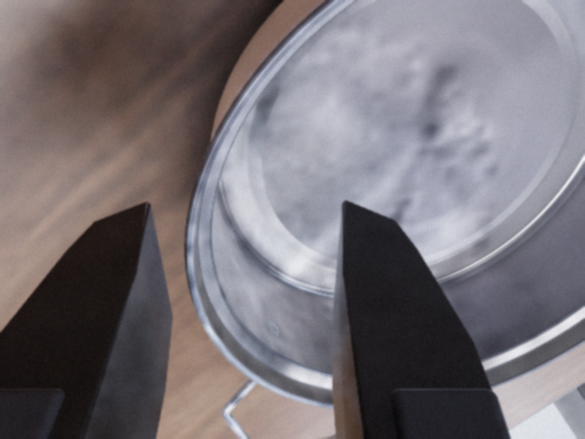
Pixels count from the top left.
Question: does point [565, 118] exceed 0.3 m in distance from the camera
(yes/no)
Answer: no

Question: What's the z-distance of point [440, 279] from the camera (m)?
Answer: 0.147 m

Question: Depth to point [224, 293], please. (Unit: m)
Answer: 0.102 m

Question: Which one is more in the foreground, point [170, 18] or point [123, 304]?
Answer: point [123, 304]

